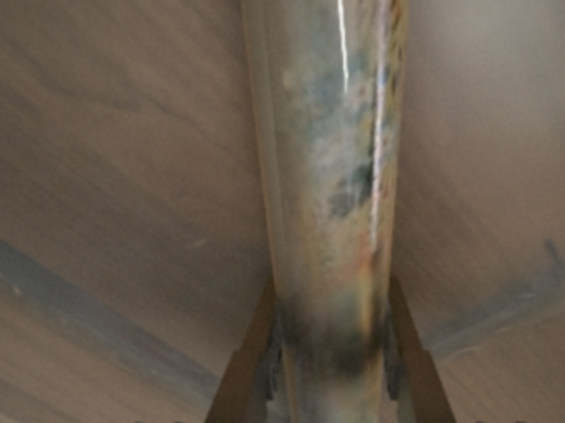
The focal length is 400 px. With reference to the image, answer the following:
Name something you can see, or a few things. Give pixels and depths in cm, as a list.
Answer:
- long mottled tube [317, 87]: 7.8 cm

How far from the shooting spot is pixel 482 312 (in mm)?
150

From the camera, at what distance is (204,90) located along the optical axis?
120 mm

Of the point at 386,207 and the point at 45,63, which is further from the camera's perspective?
the point at 45,63

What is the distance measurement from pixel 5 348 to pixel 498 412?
227mm

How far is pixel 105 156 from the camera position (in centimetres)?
13.5

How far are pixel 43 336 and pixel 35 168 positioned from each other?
83 mm

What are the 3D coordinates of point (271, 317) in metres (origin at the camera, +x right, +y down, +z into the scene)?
(-0.003, 0.033, 0.125)

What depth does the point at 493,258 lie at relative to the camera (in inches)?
5.36

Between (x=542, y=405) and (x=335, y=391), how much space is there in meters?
0.123

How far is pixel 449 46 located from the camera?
0.103 metres

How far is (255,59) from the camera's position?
0.278ft

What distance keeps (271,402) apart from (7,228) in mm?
131

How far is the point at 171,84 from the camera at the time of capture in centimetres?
12.0

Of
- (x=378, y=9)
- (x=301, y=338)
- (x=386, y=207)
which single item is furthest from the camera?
(x=301, y=338)

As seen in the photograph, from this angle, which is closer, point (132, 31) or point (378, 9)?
point (378, 9)

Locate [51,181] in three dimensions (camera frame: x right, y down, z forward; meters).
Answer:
(-0.075, -0.010, 0.143)

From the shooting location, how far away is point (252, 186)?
134 millimetres
